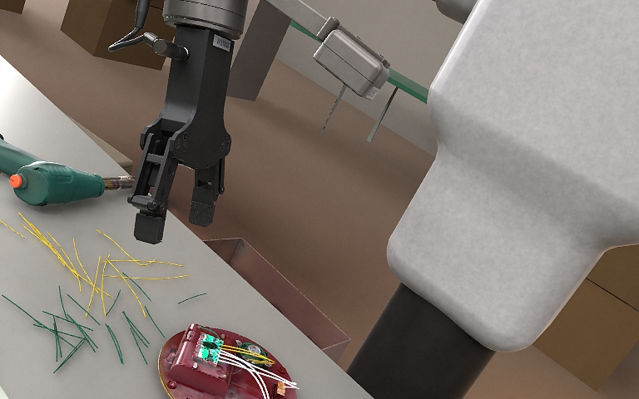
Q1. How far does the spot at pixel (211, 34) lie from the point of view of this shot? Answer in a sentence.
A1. It's about 0.379 m away.

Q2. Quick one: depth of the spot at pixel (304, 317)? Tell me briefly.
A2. Close to 1.455 m.

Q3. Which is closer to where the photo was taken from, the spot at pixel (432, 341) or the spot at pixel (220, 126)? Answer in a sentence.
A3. The spot at pixel (220, 126) is closest.

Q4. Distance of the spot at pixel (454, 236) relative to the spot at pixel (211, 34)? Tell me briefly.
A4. Best guess: 0.306 m.

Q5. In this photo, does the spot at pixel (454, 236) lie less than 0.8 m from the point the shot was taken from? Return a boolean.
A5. True

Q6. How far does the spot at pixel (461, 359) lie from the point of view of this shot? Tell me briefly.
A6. Around 0.583 m.

